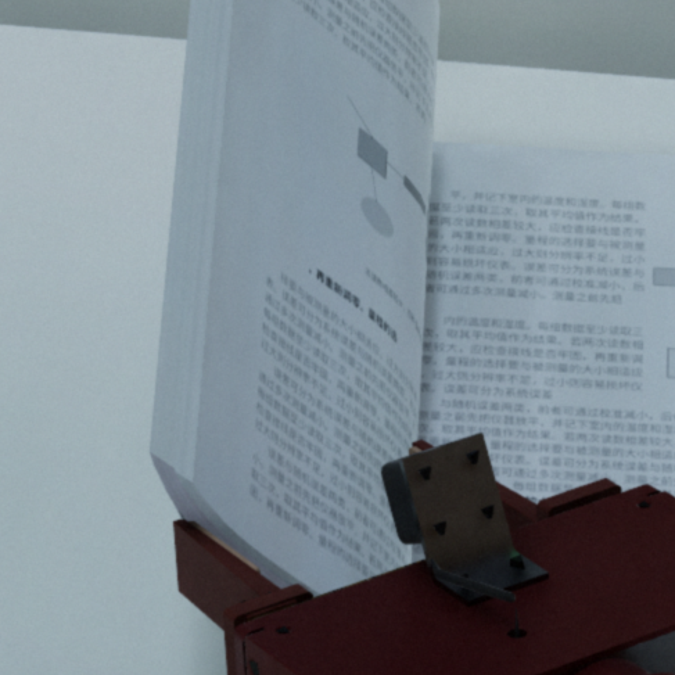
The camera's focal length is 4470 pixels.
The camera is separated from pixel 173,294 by 1.3 m.
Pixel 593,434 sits 1.5 m from the camera.
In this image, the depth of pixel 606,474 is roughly 1.5 m.
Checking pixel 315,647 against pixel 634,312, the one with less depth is pixel 315,647.
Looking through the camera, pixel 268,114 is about 1.4 m away.
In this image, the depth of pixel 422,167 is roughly 1.5 m.
